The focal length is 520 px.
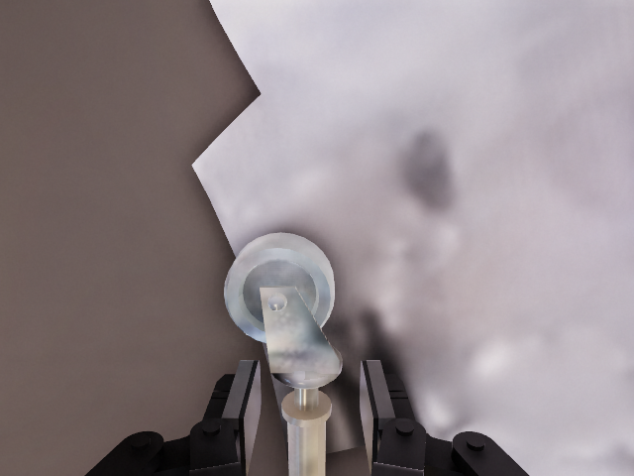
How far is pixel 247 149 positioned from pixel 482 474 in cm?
12.9

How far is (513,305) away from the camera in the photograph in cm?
19.8

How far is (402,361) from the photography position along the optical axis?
20.4 centimetres

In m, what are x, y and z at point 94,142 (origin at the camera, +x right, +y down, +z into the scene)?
(-0.084, -0.036, 0.196)

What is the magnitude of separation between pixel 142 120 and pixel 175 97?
16 mm

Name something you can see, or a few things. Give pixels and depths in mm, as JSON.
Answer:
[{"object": "caster", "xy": [278, 266], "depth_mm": 179}]

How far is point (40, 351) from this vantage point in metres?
0.212

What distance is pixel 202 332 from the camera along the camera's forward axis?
0.209 m

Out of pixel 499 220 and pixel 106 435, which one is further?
pixel 106 435

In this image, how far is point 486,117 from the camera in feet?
0.604

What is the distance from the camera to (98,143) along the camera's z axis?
19.6 centimetres

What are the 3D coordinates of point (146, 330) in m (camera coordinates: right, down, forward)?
(-0.069, 0.037, 0.209)

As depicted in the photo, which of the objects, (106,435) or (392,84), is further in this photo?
(106,435)

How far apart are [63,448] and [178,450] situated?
106 mm

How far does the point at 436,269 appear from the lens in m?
0.196

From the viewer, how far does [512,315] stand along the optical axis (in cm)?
19.8

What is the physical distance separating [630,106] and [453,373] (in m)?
0.117
